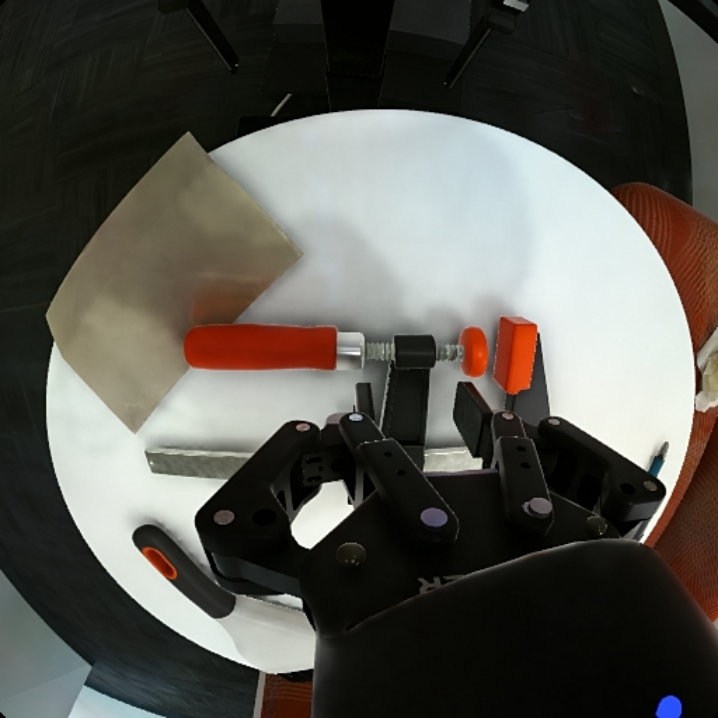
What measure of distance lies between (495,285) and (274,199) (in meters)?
0.12

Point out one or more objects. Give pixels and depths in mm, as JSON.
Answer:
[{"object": "tan rectangular sheet", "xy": [181, 244], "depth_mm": 160}, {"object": "brush", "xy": [279, 634], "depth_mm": 230}]

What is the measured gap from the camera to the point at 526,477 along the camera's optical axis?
0.08 meters

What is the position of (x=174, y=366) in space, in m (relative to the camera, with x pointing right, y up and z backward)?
(-0.108, -0.005, -0.183)

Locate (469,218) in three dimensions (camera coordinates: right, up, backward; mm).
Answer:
(57, 74, -165)

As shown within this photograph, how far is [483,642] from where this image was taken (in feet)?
0.09

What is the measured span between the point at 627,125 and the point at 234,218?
135.4 cm

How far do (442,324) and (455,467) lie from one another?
86 mm

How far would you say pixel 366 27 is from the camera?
255 mm

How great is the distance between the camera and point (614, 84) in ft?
2.27

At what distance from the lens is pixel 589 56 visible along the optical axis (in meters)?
0.66

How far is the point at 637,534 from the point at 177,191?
243 mm

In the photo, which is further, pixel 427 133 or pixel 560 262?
pixel 560 262

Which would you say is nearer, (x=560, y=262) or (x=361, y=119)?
(x=361, y=119)

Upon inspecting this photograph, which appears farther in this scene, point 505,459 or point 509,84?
point 509,84

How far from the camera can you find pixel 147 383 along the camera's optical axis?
7.28 inches

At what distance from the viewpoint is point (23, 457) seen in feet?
3.43

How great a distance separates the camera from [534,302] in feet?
0.59
